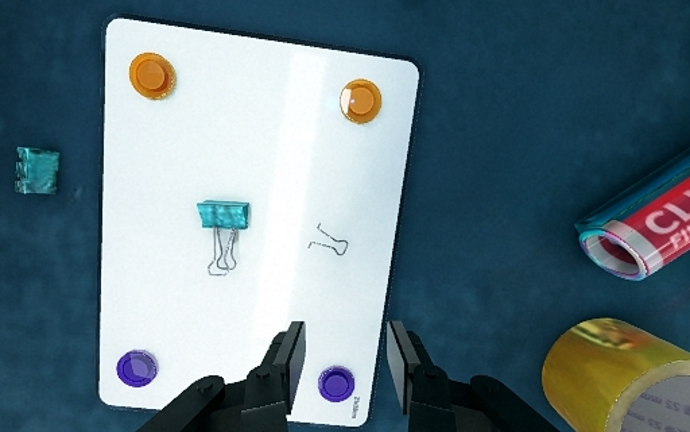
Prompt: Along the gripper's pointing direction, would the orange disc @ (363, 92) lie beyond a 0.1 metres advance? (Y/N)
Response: N

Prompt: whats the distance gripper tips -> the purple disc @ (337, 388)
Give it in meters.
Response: 0.10 metres

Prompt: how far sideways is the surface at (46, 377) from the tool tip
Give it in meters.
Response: 0.25 metres left

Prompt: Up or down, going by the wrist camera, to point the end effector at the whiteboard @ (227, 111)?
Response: up

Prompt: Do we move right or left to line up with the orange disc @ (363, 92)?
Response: right

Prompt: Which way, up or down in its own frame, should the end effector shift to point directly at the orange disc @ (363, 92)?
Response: up

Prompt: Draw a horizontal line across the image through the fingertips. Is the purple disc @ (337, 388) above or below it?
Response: below

